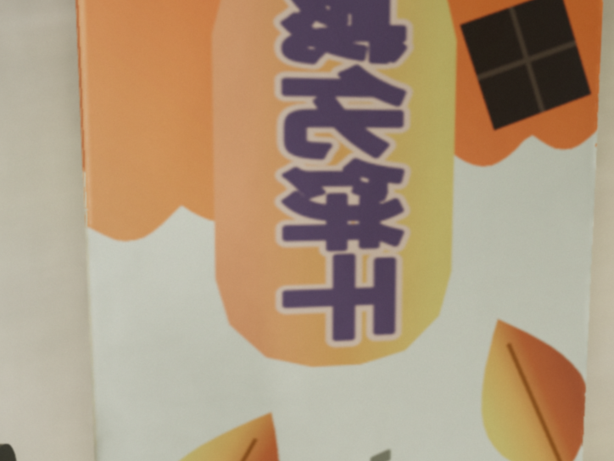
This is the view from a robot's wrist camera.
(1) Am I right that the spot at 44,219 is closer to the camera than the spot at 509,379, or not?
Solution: No.
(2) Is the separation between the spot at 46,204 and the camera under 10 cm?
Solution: No.
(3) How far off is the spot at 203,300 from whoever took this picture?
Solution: I'd estimate 14.2 cm.
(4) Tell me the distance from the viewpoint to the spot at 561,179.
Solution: It's about 15.3 cm away.
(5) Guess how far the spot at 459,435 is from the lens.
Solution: Its depth is about 15.3 cm.
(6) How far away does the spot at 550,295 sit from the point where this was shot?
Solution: Around 15.4 cm.
